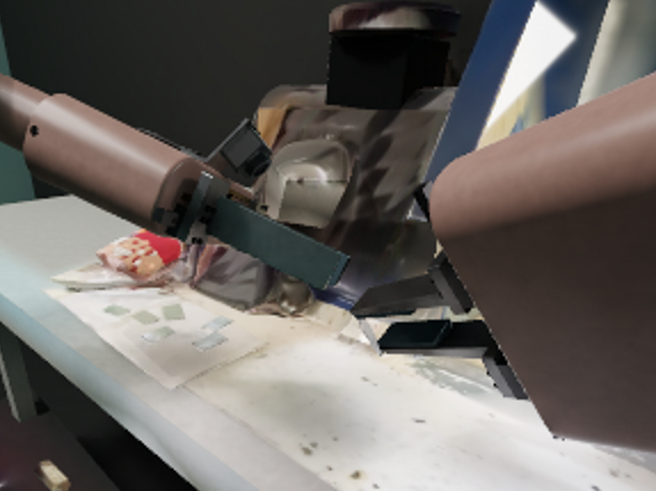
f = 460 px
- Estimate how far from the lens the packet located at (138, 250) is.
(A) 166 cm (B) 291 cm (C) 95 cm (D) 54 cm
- (D)
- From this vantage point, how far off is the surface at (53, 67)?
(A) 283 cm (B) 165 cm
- (B)
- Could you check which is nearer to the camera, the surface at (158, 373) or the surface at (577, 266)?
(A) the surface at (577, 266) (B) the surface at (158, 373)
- (A)
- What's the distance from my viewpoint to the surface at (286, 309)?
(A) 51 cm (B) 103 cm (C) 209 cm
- (A)
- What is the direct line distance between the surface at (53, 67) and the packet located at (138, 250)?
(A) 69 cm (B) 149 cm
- (B)
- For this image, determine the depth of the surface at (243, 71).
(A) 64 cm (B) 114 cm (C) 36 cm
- (B)
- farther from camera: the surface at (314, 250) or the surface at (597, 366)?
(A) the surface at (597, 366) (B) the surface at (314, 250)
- (B)
